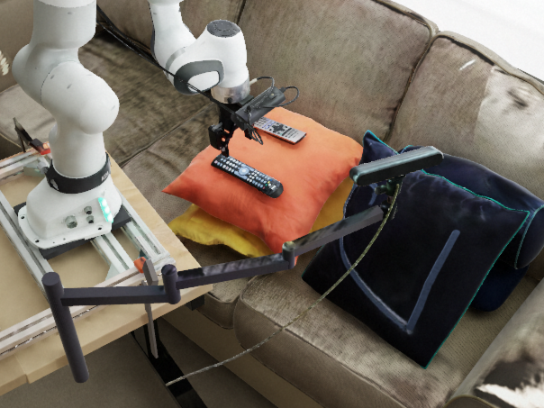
If you measured straight from the surface at (303, 263) to the black remote controller @ (231, 170) with a ruler, what would you get? Tell me briefly. Somewhere around 0.30 metres.
What's the depth of the grey remote controller @ (296, 135) in this frame? Tell me briefly. About 2.13 metres.
I'd like the distance from the camera to the black remote controller @ (231, 170). Tell me briefly. I'd estimate 2.06 metres.
Is the surface at (303, 263) nearer than 4 metres to the camera or not? Return a boolean. True
How much is the distance from the grey remote controller @ (296, 135) to the surface at (62, 154)? Tell me briefly. roughly 0.69 metres
